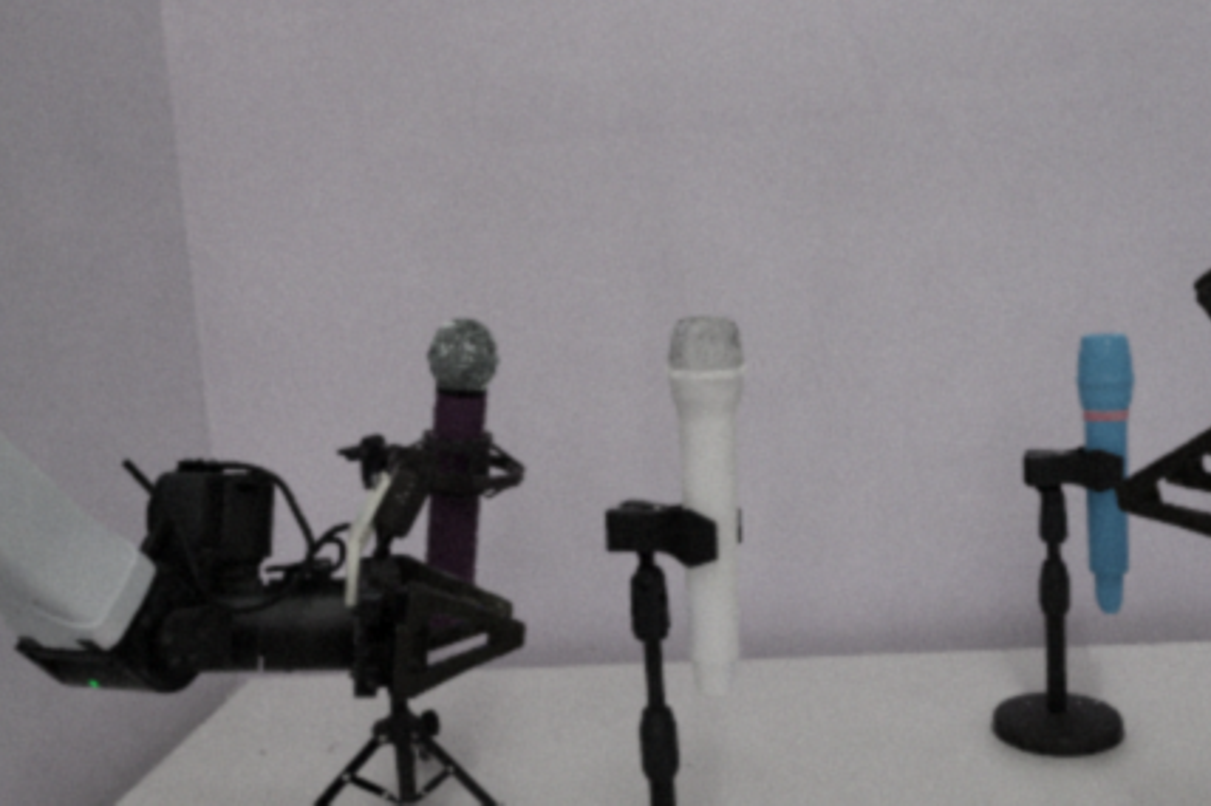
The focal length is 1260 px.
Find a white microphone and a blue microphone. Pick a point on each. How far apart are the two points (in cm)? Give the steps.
White microphone: pixel (700, 371), depth ~ 73.7 cm
Blue microphone: pixel (1110, 386), depth ~ 102.5 cm
Difference across the image ~ 33.6 cm
Depth difference = 102.5 - 73.7 = 28.8 cm
Distance = sqrt(difference across the image**2 + depth difference**2) = sqrt(33.6**2 + 28.8**2) = 44.3 cm
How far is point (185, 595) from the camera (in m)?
0.696
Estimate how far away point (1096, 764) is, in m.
1.032
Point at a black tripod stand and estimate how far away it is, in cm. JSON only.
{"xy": [403, 731], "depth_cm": 100.0}
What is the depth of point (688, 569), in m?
0.772
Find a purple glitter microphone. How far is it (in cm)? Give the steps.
Location: (471, 369)
Edges: (464, 319), (464, 441)
Size in the image = 441 - 319 = 122 px
Real size ~ 8.8 cm
Depth = focal length * real size / size in the image = 1260 * 8.8 / 122 = 90.9 cm
